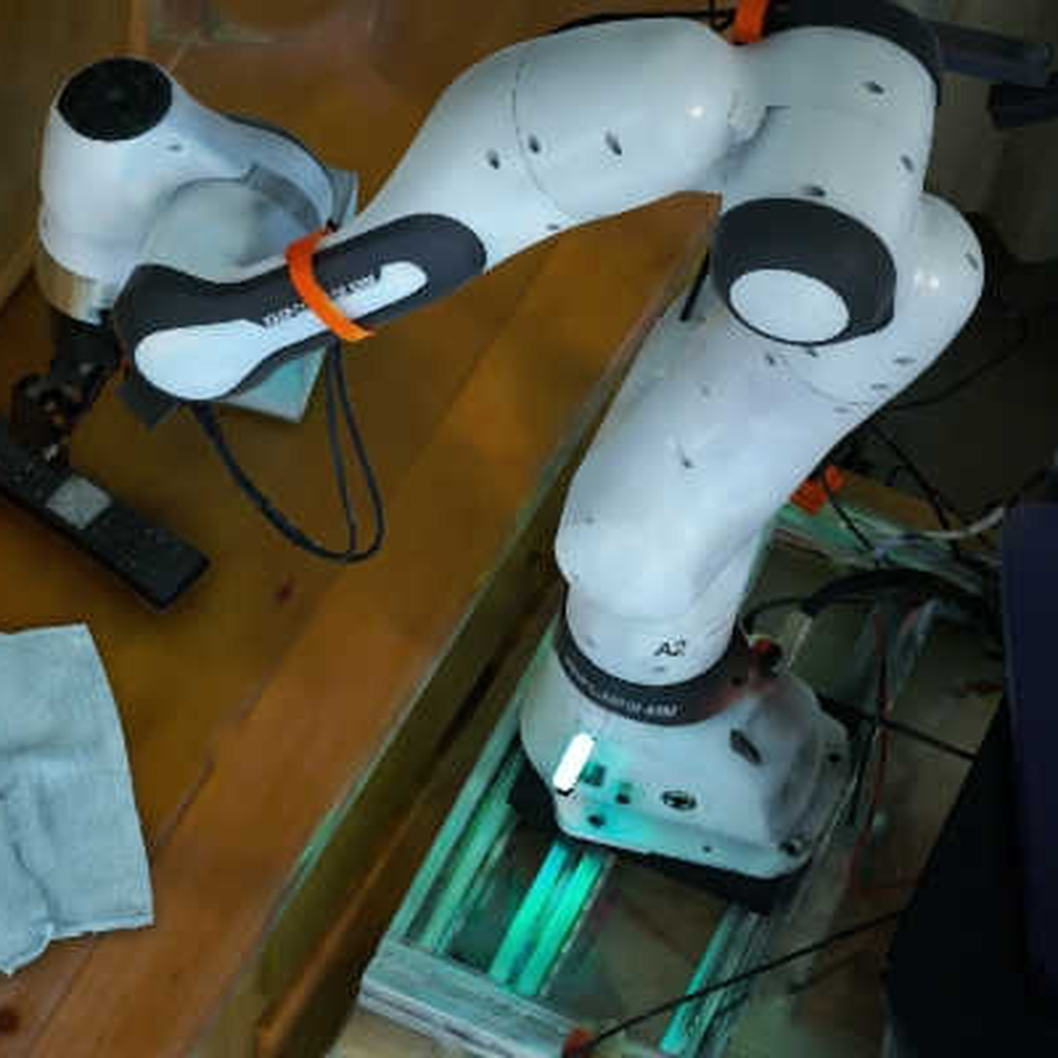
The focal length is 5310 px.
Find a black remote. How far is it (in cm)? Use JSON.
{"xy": [93, 530], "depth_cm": 355.0}
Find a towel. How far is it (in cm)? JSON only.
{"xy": [9, 808], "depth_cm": 344.4}
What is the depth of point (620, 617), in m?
3.277
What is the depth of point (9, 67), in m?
3.473
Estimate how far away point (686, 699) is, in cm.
346.3
